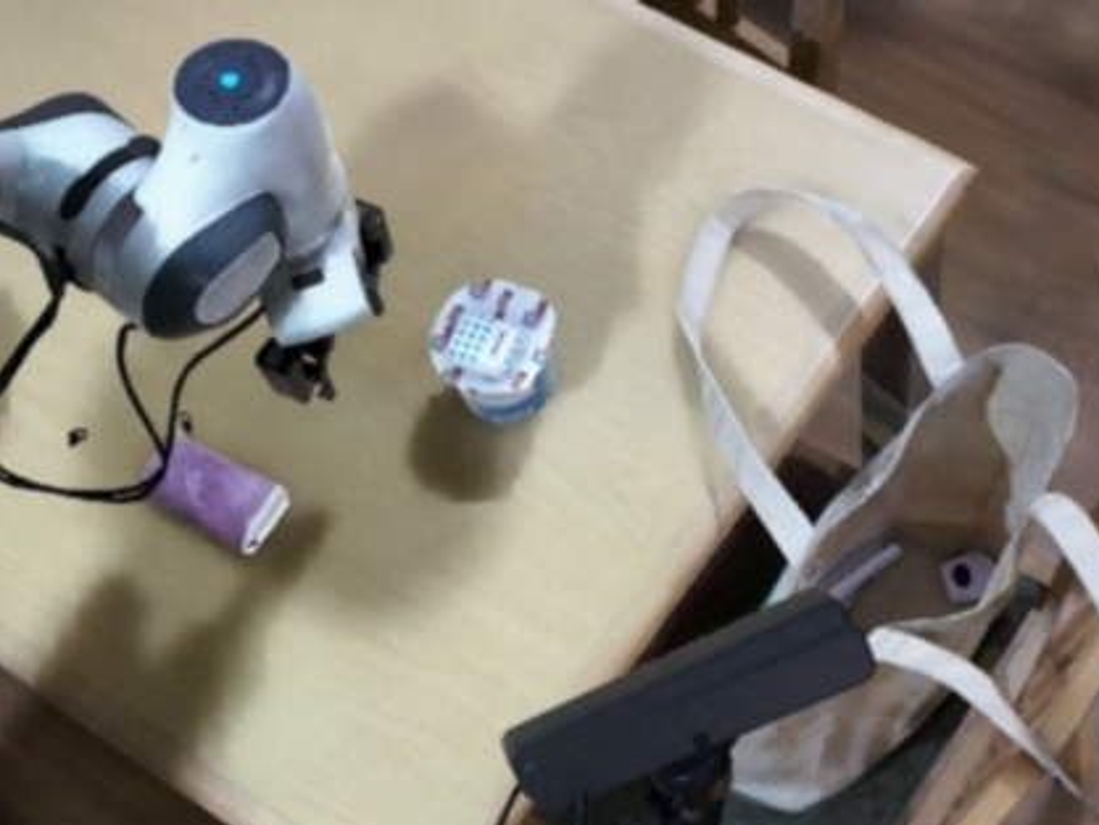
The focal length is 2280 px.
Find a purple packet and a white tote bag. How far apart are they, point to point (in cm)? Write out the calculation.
Purple packet: pixel (198, 486), depth ≈ 181.5 cm
White tote bag: pixel (1021, 415), depth ≈ 176.2 cm
Difference in the image plane ≈ 64.3 cm
Depth difference = 181.5 - 176.2 = 5.3 cm
Straight-line distance = sqrt(difference in the image plane^2 + depth difference^2) = sqrt(64.3^2 + 5.3^2) = 64.5 cm
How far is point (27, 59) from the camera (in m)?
2.02
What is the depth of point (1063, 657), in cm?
171.2
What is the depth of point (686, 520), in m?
1.74
